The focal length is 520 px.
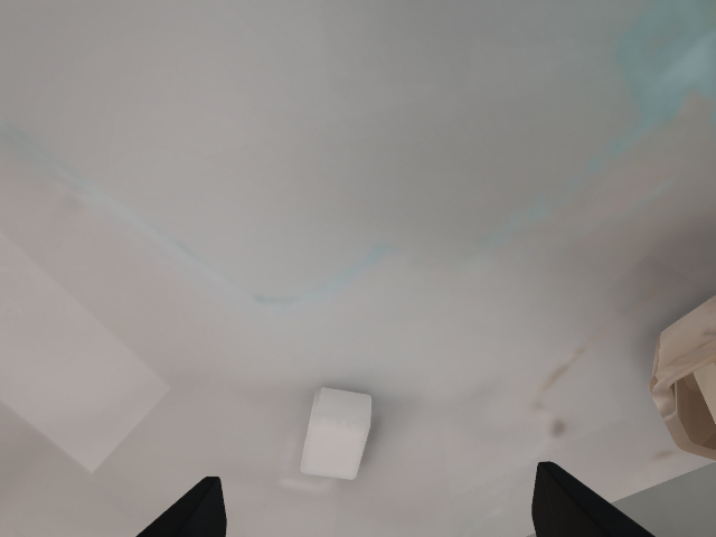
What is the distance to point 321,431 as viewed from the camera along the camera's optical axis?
0.938 feet

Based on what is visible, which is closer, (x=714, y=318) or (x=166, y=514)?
(x=166, y=514)

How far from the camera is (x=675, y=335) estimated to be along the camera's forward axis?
24.8 centimetres

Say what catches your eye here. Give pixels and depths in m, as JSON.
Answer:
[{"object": "small white charger cube", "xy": [349, 426], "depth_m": 0.282}]

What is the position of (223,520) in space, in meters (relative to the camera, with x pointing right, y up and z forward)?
(-0.028, -0.052, 0.106)

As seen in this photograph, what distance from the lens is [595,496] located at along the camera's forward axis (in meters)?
0.086

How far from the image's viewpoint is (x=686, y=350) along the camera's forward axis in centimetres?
23.2

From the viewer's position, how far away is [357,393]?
298 millimetres

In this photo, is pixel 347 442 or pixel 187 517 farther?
pixel 347 442

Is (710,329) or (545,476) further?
(710,329)

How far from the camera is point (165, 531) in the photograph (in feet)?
0.269

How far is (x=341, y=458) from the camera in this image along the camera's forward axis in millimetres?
299

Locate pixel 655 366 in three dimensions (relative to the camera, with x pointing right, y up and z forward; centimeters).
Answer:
(14.1, -4.6, 24.5)

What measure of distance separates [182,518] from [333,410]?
0.203 meters

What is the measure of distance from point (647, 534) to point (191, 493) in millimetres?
75

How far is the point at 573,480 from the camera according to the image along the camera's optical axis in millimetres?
92

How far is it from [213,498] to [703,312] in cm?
23.9

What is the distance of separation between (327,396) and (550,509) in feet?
0.676
